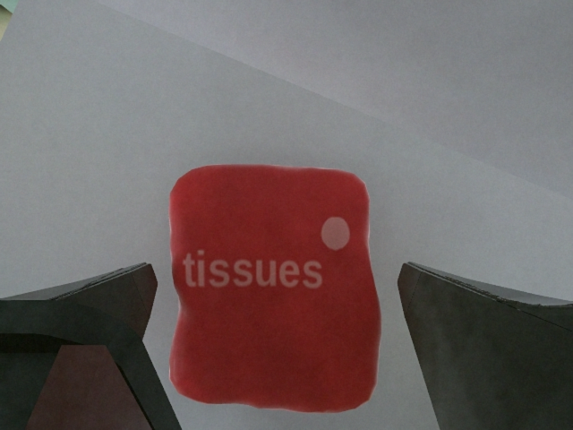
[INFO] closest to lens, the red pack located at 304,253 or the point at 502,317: point at 502,317
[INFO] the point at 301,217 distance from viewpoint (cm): 14
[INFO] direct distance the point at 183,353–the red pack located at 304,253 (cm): 5
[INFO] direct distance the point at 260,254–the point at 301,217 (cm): 2
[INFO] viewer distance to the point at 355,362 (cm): 14
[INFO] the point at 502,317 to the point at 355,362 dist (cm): 6
